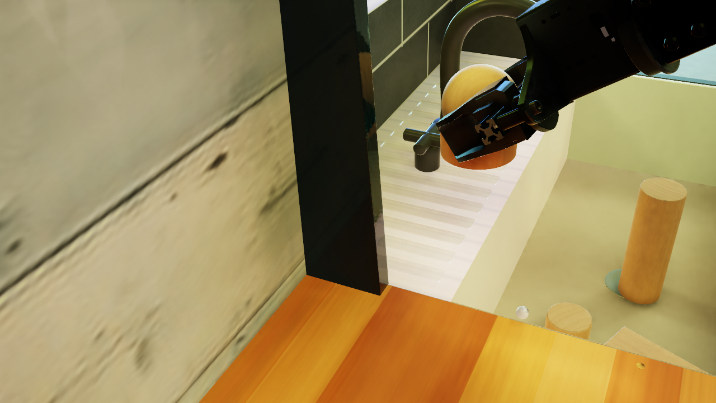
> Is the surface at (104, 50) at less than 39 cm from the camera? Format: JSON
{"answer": true}
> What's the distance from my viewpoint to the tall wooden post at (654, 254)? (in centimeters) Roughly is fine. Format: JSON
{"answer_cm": 48}
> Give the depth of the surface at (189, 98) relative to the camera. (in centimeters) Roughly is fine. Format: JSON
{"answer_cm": 27}
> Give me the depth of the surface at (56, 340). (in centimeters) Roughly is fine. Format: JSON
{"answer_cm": 24}
